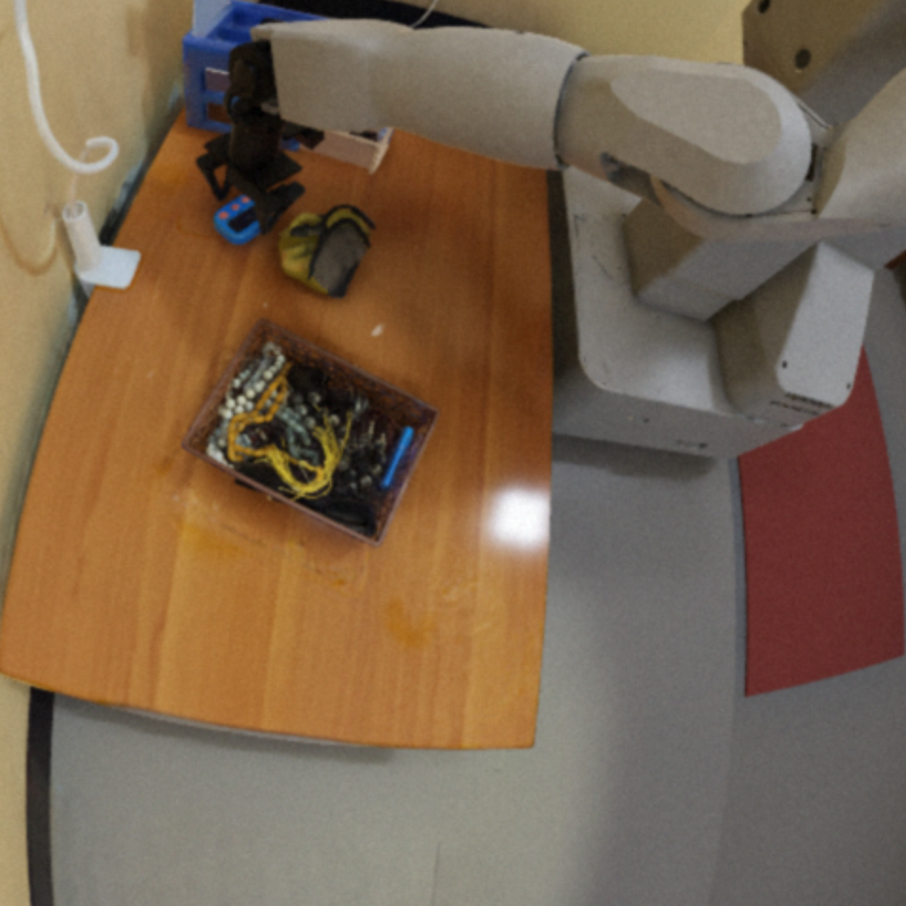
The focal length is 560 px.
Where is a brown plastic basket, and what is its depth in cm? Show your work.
Location: (251, 340)
Edges: (217, 381), (409, 480)
Apparent size = √((409 - 217)² + (480 - 381)²) = 216 px
Real size ≈ 21.5 cm
Distance from the camera = focal length · real size / apparent size = 560 · 21.5 / 216 = 55.7 cm
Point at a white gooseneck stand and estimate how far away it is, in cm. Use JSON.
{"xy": [91, 271], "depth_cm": 59.6}
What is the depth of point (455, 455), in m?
0.636
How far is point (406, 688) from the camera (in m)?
0.527
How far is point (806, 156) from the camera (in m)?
0.262
